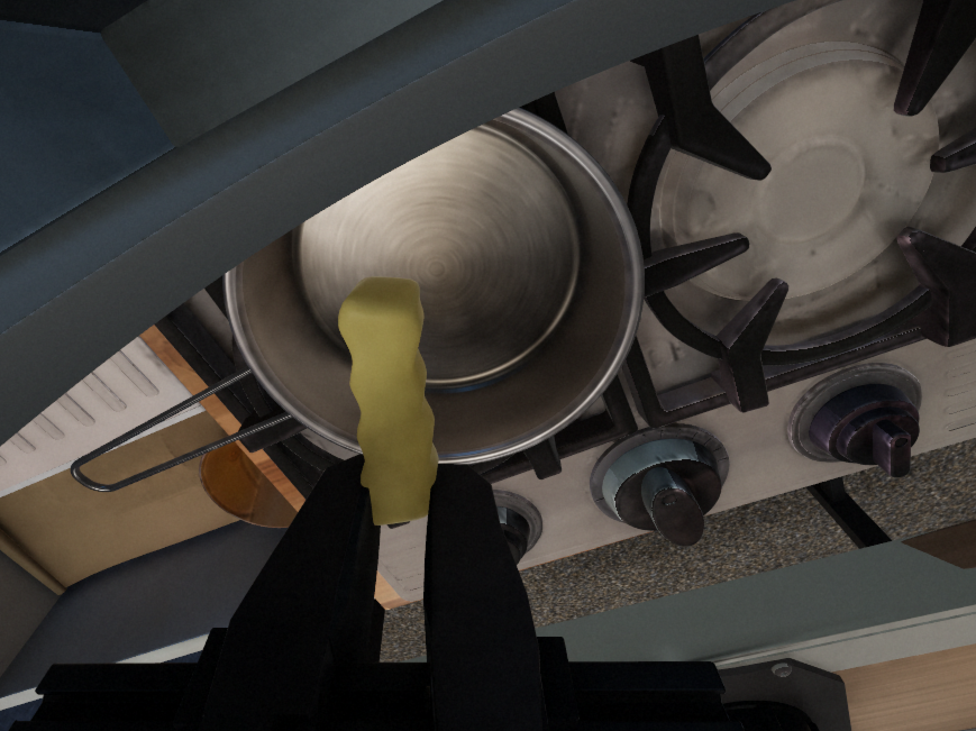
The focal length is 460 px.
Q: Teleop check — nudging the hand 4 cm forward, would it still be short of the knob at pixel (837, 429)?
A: Yes.
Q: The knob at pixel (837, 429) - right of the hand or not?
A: Yes.
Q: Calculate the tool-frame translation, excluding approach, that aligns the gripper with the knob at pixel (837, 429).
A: Right by 15.8 cm; down by 3.9 cm.
